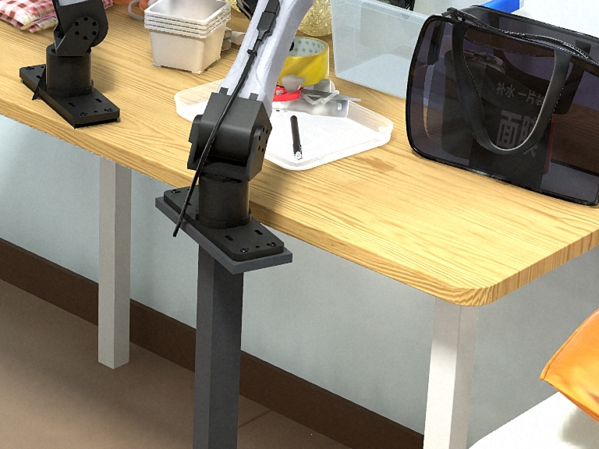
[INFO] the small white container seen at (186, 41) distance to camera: 10.2 feet
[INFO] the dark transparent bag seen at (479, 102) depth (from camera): 9.2 feet
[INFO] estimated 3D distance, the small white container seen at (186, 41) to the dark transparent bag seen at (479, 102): 1.7 feet
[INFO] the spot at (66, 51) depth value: 9.6 feet
